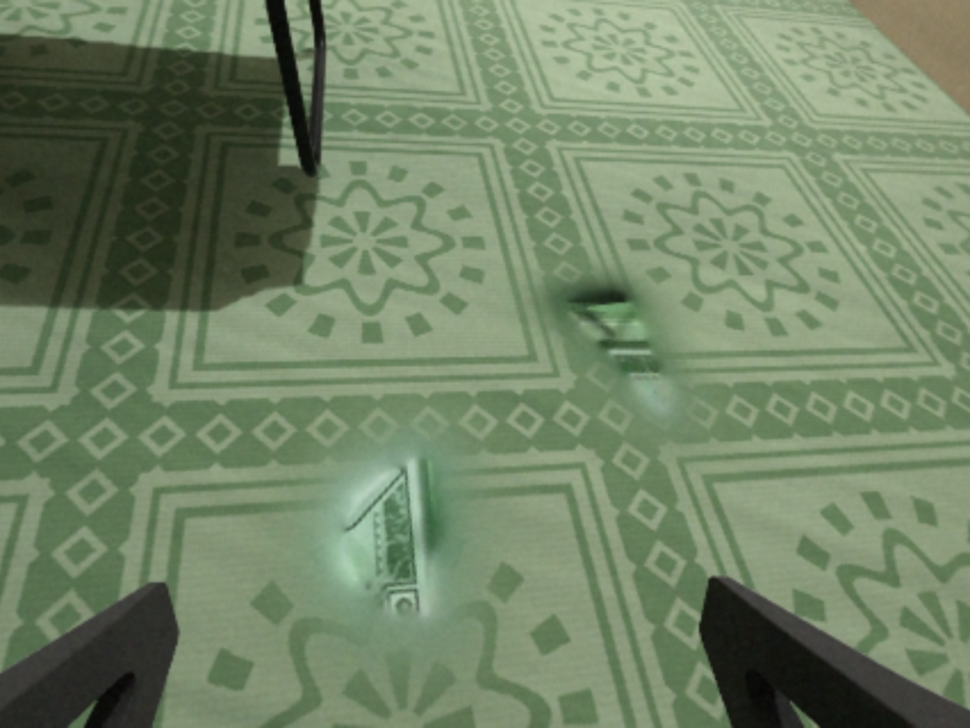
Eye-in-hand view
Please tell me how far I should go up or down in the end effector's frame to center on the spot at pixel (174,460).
Down 144 mm.
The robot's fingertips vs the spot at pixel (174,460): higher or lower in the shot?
Lower.
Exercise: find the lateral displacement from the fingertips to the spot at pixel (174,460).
Left 193 mm.
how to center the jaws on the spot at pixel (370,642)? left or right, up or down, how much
Left 39 mm, then down 229 mm.
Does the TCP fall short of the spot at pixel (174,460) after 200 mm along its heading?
Yes.
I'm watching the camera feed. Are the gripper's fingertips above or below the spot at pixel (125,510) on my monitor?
Below.
